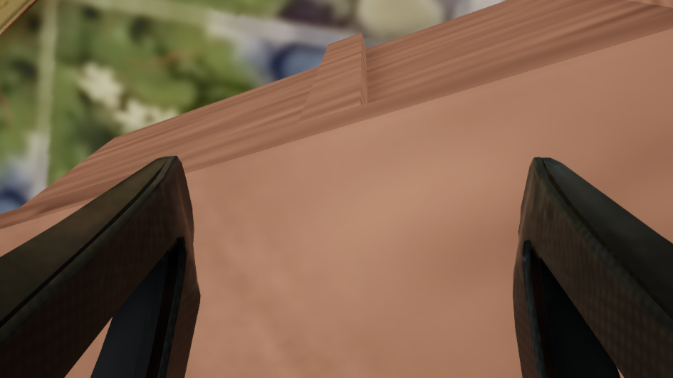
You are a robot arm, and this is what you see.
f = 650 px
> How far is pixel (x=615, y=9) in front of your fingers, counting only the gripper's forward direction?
14.2 centimetres
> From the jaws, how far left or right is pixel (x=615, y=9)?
9.2 centimetres right
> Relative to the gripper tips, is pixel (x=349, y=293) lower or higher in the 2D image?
lower
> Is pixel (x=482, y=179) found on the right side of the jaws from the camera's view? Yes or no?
yes
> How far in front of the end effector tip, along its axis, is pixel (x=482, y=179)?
4.5 centimetres
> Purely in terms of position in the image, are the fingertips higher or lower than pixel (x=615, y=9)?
lower
